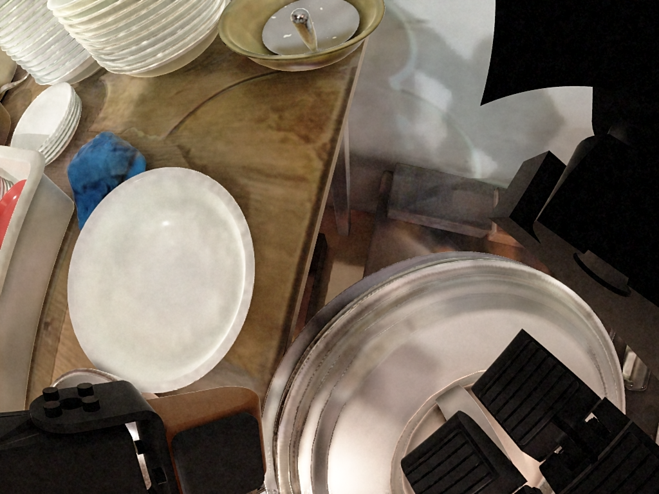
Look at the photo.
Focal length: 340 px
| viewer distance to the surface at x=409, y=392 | 19.7 cm |
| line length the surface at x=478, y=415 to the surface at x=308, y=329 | 13.9 cm |
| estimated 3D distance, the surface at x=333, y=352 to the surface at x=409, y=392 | 5.9 cm |
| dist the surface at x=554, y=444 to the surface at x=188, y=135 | 36.9 cm |
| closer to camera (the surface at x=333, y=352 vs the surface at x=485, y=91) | the surface at x=485, y=91 |
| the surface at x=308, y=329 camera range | 25.3 cm |
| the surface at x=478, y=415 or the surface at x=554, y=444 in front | the surface at x=554, y=444 |
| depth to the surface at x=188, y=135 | 31.8 cm |
